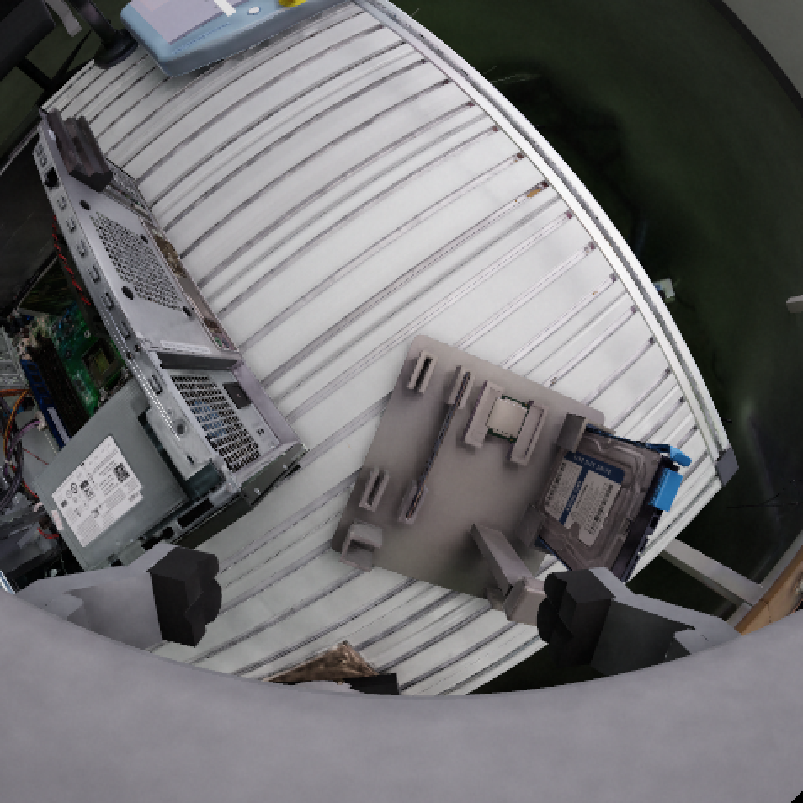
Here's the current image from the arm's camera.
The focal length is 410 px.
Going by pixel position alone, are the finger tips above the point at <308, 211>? No.
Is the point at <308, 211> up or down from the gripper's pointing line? To aim directly at the point at <308, 211>, the end effector must shift, in its own frame, up.
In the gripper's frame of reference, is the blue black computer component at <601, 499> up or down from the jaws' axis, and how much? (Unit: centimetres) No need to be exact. Move the gripper 4cm down.
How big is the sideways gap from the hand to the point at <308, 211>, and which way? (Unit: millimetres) 75mm to the left, roughly.
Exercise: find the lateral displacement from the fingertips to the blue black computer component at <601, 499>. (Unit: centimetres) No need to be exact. 16cm to the right or so.
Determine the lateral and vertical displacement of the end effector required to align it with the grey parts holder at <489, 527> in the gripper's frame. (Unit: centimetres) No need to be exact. Move the gripper 10cm to the right and 10cm down.
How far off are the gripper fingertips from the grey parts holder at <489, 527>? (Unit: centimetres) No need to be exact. Around 31cm to the grey parts holder at <489, 527>.
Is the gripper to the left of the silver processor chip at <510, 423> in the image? Yes.
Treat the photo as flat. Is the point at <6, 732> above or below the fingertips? In the photo, the point at <6, 732> is below the fingertips.
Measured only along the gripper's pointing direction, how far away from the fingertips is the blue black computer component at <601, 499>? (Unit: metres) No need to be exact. I'd say 0.18m.
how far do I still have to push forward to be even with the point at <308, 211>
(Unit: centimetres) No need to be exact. 29cm more.
